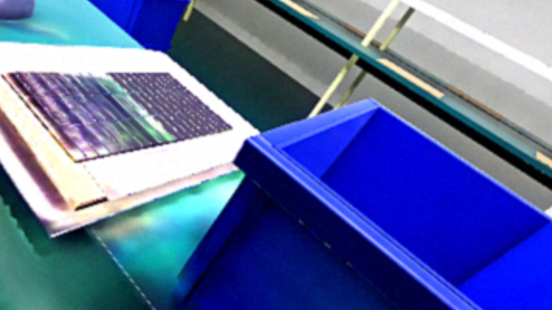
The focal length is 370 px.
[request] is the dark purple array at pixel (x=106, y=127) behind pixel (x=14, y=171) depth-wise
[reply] yes
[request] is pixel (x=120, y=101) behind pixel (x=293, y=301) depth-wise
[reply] yes
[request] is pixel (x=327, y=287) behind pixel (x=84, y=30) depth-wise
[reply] no
